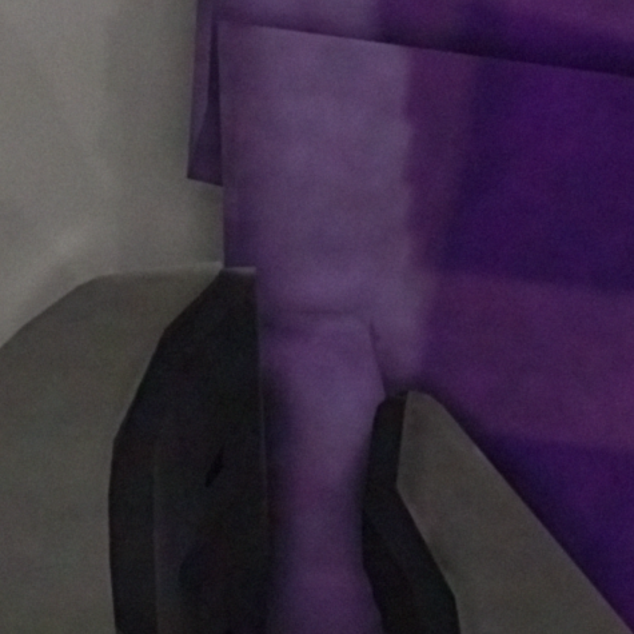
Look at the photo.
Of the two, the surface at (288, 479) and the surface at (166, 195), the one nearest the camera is the surface at (288, 479).
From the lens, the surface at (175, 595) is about 0.098 m away.
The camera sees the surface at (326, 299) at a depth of 0.126 m.
